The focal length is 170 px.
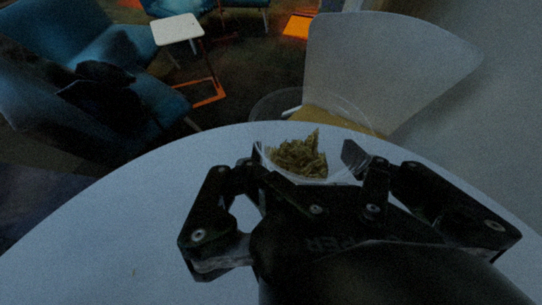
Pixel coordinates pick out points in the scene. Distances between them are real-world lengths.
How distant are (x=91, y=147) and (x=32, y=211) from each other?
645 mm

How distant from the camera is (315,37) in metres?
0.551

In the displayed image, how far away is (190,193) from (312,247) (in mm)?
218

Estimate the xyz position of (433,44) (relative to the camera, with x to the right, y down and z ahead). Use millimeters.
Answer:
(457, -302, 469)

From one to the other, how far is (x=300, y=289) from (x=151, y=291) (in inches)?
9.16

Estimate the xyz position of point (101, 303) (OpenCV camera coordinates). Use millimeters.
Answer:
(-181, 162, 178)

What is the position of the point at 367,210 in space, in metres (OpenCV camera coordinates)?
(0.043, 0.026, 0.074)

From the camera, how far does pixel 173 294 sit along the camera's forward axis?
18.3 centimetres

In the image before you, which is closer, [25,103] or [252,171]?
[252,171]

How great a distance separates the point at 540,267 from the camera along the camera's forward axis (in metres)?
0.200

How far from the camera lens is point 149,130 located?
108.5 centimetres

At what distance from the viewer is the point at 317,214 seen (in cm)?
7.0

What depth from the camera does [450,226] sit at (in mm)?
75

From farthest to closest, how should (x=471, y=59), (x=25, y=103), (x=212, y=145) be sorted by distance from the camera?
(x=25, y=103)
(x=471, y=59)
(x=212, y=145)

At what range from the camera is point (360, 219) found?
2.78 inches

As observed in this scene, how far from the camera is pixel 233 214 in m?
0.225

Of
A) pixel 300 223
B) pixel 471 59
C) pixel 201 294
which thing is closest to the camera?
pixel 300 223

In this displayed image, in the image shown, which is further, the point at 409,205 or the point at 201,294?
the point at 201,294

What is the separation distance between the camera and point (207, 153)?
27.1 centimetres

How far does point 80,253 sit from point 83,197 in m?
0.075

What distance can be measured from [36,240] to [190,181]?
0.188 metres

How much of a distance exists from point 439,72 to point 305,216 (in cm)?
68.2

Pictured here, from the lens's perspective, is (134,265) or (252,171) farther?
(134,265)
